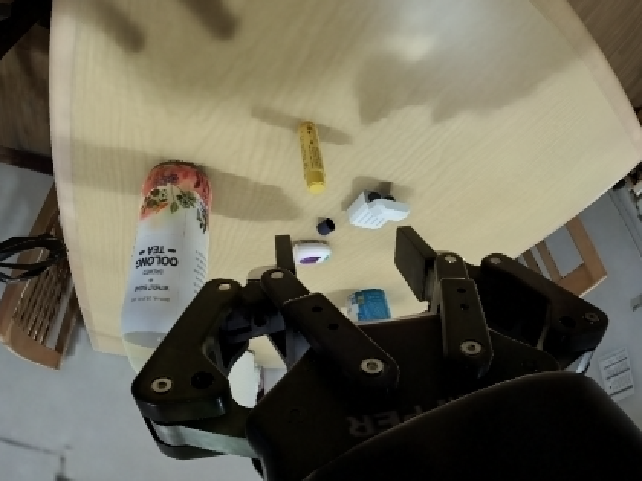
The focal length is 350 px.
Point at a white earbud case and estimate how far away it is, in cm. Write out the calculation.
Pixel: (367, 214)
Edges: (351, 205), (406, 216)
Apparent size = √((406 - 351)² + (216 - 205)²) = 56 px
Real size ≈ 5.9 cm
Distance from the camera = focal length × real size / apparent size = 350 × 5.9 / 56 = 36.9 cm
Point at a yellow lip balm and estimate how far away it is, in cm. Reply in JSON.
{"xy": [314, 177], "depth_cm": 24.3}
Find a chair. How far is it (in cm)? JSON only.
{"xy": [8, 321], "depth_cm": 53.1}
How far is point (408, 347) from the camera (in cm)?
8.3
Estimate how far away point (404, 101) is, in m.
0.268
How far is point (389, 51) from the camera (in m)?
0.230
